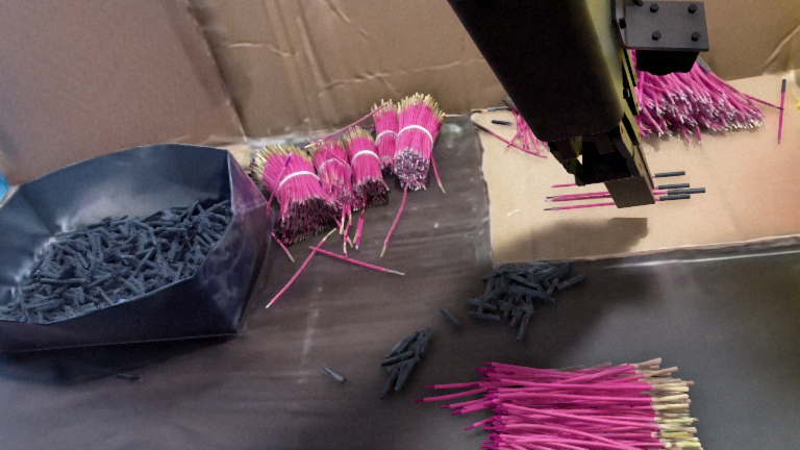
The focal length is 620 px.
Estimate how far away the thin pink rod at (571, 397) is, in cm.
28.4
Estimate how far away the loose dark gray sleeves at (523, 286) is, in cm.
40.5
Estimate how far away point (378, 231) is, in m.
0.482
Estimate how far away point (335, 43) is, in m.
0.579
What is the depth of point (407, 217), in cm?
48.9
